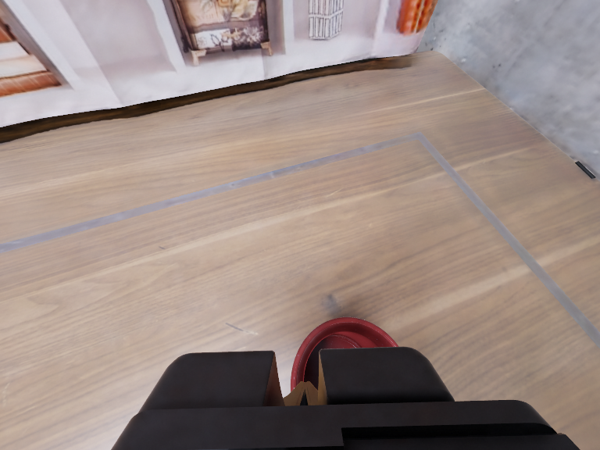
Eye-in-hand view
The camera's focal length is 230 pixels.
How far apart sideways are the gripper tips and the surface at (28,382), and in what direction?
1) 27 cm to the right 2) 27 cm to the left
2)
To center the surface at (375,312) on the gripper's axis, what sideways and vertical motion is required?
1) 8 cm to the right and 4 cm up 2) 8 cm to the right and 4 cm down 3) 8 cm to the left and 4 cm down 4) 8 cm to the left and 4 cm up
2)
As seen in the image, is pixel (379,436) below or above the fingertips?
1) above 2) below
2)
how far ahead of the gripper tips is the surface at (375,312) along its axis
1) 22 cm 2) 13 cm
2)
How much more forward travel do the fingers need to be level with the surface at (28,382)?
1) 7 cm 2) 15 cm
1)
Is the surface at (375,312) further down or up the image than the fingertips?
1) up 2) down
1)
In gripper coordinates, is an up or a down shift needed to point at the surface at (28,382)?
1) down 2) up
1)
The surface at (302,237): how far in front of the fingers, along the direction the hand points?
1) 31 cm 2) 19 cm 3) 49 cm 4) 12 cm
2)
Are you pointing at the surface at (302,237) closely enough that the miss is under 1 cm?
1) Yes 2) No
2)
